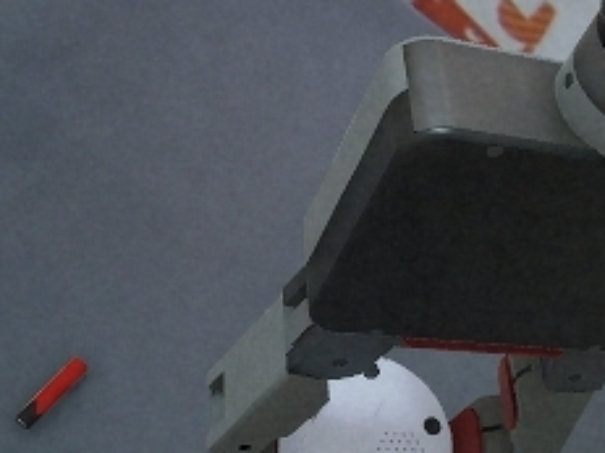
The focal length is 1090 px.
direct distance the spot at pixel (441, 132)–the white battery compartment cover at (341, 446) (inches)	9.8
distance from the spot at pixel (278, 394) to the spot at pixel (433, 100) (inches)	6.4
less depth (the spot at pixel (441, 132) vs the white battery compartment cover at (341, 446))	spot at pixel (441, 132)
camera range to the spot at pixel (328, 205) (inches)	14.6
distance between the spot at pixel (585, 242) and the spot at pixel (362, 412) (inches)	8.1
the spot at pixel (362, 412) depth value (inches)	20.8
